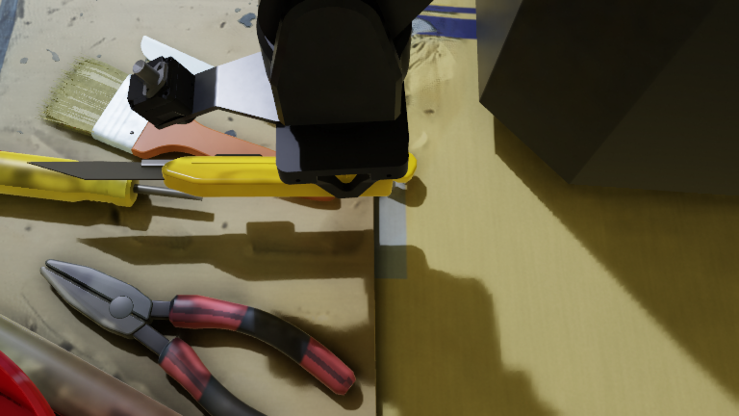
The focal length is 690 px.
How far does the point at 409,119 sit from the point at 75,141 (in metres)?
0.24

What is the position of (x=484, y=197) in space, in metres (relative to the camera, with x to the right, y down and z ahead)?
(0.085, -0.007, 0.514)

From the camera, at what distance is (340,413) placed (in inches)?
17.07

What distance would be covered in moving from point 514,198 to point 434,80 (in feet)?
0.38

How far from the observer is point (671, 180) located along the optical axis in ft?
1.56

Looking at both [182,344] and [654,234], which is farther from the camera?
[654,234]

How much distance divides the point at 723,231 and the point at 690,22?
9.68 inches

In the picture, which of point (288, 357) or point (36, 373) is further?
point (288, 357)

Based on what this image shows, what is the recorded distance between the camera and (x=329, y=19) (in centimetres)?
26.1

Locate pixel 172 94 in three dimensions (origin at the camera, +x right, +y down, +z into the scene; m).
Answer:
(-0.097, -0.056, 0.343)

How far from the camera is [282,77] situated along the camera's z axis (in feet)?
0.95

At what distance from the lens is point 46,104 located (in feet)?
1.65

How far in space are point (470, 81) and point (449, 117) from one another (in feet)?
0.13

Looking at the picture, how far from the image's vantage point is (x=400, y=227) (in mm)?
499

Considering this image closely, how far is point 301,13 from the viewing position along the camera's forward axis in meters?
0.26

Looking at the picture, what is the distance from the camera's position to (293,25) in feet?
0.86

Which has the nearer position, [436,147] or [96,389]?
[96,389]
